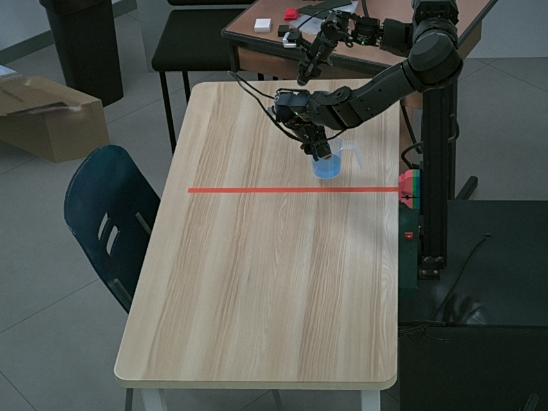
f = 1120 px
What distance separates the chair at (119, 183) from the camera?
2.97 metres, roughly.

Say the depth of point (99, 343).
That's 3.54 metres.

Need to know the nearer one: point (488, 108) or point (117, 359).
Point (117, 359) is closest.

